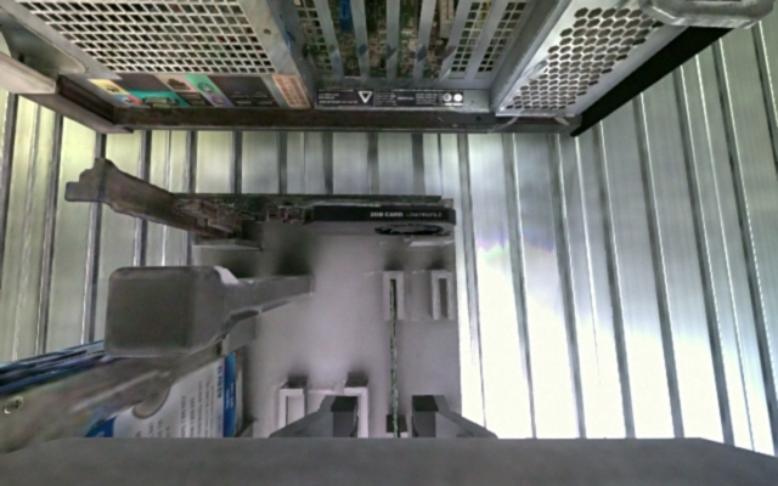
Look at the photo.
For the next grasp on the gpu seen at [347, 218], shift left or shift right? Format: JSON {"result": "left"}
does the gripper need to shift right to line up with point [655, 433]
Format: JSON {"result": true}
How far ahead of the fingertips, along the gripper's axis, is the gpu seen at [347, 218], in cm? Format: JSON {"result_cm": 2.0}
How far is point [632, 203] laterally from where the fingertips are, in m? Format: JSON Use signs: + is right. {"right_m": 0.214}
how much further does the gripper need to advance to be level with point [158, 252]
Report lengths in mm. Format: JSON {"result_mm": 105}
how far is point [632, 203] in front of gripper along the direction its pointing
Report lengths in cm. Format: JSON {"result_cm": 10.8}
